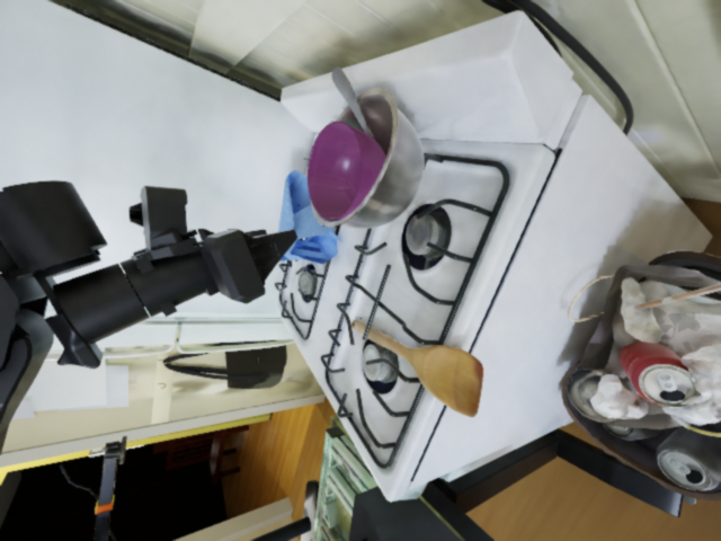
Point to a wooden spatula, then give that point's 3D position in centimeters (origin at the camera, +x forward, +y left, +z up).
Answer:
(459,373), at (34.3, -11.4, -12.0)

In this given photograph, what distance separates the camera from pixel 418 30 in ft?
1.321

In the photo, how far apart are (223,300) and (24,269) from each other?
0.705 meters

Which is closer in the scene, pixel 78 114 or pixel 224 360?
pixel 78 114

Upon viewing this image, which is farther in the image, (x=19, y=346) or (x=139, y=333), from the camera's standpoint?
(x=139, y=333)

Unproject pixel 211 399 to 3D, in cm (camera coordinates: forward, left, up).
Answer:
(191.9, 96.8, -83.7)

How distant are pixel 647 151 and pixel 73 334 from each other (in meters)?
0.919

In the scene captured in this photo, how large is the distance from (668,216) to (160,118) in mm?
1058

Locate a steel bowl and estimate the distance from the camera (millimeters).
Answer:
(406,140), 326 millimeters

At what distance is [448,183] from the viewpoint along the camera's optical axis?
424 millimetres

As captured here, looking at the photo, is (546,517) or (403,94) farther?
(546,517)

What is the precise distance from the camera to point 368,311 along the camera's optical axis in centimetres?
55.0

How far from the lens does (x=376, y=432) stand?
49.5cm

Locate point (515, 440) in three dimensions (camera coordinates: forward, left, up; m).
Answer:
(0.602, -0.315, -0.345)

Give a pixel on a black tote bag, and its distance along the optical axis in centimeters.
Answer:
(245, 370), 189.6 centimeters

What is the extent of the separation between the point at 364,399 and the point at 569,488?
1008 mm

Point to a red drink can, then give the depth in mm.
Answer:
(666, 375), 364 mm

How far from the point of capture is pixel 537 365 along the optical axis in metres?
0.506

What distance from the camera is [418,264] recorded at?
0.533 meters

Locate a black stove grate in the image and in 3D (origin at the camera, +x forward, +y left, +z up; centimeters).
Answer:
(421, 387), at (39.6, -8.2, -15.6)

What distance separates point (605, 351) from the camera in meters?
0.527

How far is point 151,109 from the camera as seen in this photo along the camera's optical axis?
65.0cm
